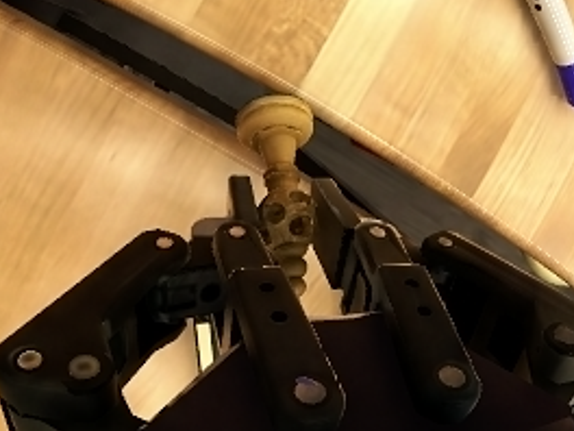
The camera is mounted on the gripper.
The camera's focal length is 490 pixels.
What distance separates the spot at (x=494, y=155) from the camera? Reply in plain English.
The z-distance from the camera to the spot at (x=494, y=155) is 227 mm.
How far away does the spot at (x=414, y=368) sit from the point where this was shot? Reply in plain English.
The estimated depth of the spot at (x=414, y=368) from the camera is 80 mm.
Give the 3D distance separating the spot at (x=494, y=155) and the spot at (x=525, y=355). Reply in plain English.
The real-world distance between the spot at (x=494, y=155) and the spot at (x=525, y=355) is approximately 147 mm.
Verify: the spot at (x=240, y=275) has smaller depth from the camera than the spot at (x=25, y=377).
no
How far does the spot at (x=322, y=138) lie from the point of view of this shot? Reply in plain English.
From where the picture was taken, the spot at (x=322, y=138) is about 1238 mm away.
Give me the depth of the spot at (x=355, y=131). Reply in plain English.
In this image, the depth of the spot at (x=355, y=131) is roughly 209 mm.
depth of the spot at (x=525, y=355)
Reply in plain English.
Measured from the camera, the spot at (x=525, y=355) is 102 mm away.
